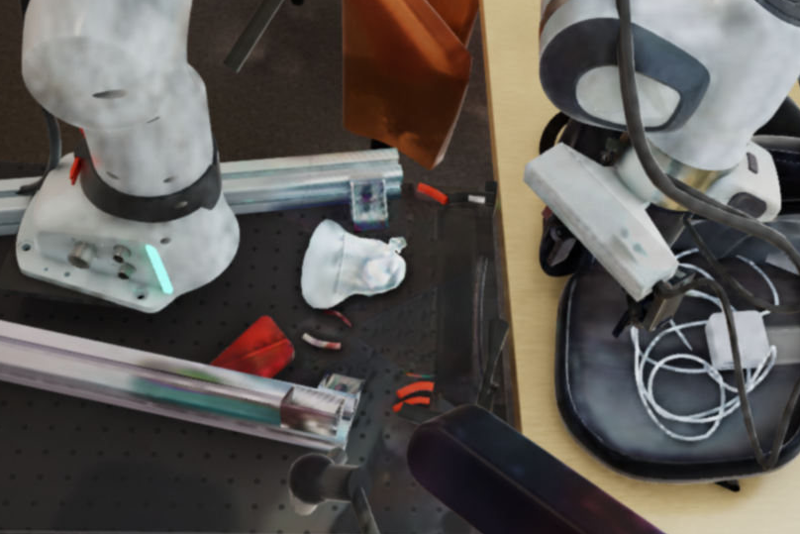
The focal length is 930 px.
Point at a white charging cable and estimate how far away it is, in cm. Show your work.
Pixel: (714, 376)
Edge pixels: (639, 395), (709, 364)
Size in the image = √((709 − 639)² + (395 − 364)²) = 77 px
Actual size ≈ 8.1 cm
Distance from the camera = focal length × actual size / size in the image = 930 × 8.1 / 77 = 97.8 cm
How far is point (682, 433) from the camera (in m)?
0.961
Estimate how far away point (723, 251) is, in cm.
104.9
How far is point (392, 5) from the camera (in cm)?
141.2
